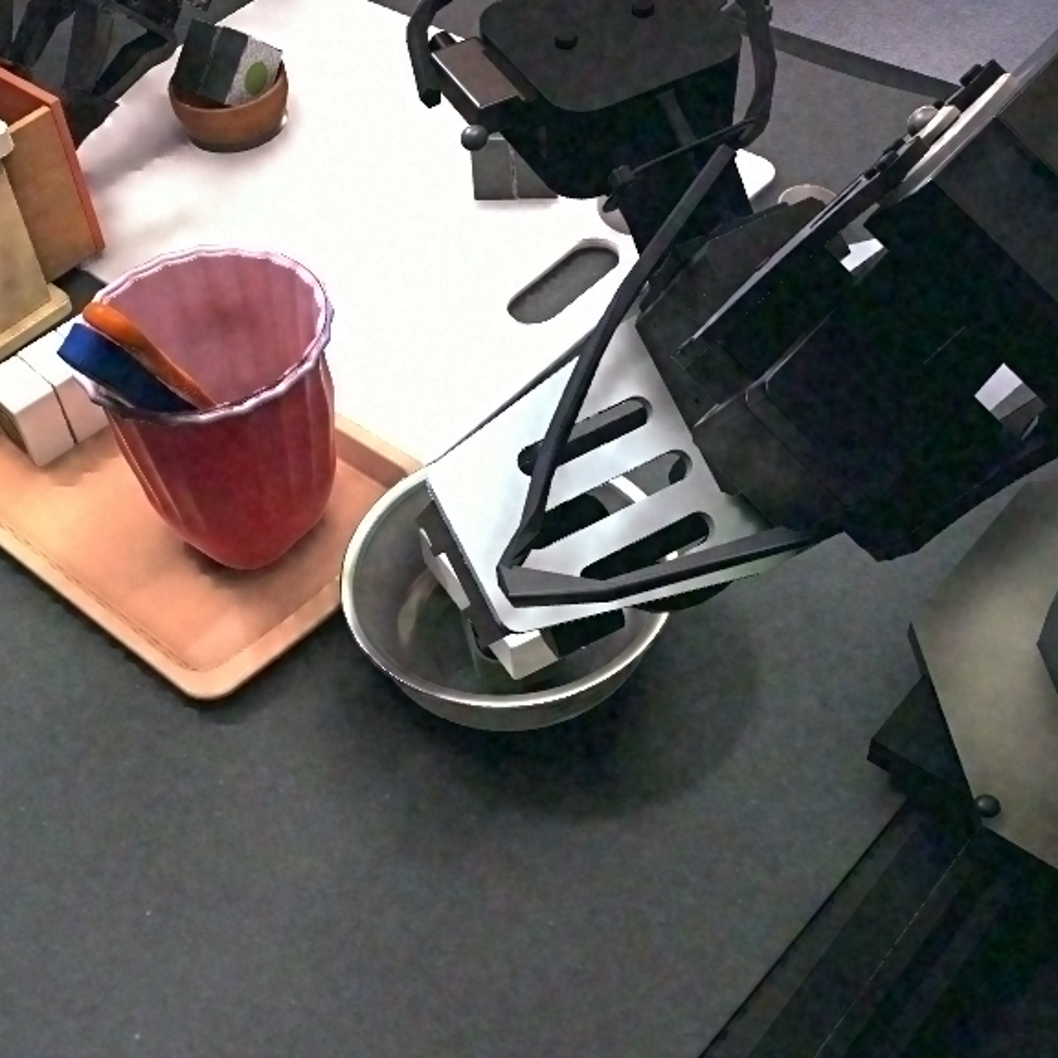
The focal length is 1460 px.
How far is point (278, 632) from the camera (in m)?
0.584
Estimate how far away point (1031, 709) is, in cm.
49.8
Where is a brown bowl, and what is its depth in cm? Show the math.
Position in the image: (265, 122)
Opposite edges: (179, 119), (286, 101)
Span in pixels = sqrt((286 - 179)^2 + (119 - 101)^2) = 109 px
Actual span: about 6.1 cm
Depth = focal length * actual span / span in pixels = 1460 * 6.1 / 109 = 81.7 cm
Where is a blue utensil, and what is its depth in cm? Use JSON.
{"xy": [98, 357], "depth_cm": 48.5}
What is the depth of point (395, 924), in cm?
50.9
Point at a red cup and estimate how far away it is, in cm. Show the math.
Position in the image: (272, 416)
Opposite edges: (201, 244), (206, 554)
Span in pixels = sqrt((206 - 201)^2 + (554 - 244)^2) = 310 px
Actual span: about 12.5 cm
Depth = focal length * actual span / span in pixels = 1460 * 12.5 / 310 = 58.9 cm
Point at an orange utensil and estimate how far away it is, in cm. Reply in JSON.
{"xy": [173, 377], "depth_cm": 50.1}
